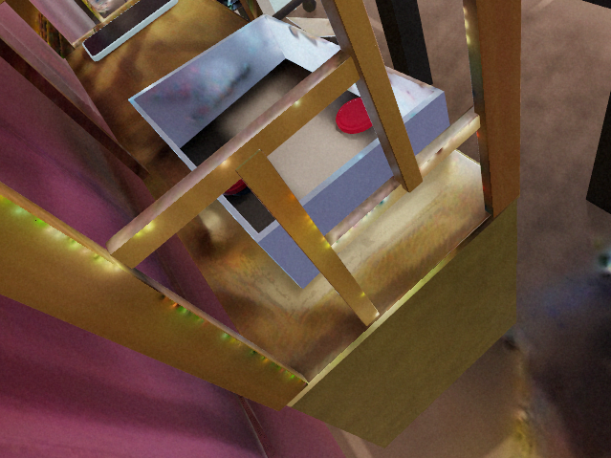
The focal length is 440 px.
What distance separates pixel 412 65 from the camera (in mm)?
885

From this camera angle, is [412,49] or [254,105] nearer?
[254,105]

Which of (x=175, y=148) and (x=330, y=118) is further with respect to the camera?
(x=330, y=118)

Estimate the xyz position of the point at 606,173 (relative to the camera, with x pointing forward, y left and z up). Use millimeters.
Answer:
(614, -432, 80)

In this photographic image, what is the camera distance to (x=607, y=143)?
0.573m

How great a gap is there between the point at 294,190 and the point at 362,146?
0.080 metres

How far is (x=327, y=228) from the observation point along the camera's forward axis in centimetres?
35.0

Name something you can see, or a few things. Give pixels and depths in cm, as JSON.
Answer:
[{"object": "black phone", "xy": [158, 7], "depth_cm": 75.0}]

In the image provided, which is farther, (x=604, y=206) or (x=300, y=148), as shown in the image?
(x=604, y=206)

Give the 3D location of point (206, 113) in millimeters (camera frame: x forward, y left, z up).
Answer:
(532, 118, 138)

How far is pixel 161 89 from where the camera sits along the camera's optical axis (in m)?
0.485

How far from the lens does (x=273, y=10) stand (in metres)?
1.283

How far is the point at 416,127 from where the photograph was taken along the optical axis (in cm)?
35.0

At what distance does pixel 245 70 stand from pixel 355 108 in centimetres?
16.0

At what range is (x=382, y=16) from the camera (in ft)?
2.709

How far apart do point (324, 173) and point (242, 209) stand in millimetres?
90

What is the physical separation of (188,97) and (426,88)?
0.917 ft

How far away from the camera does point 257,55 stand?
0.528m
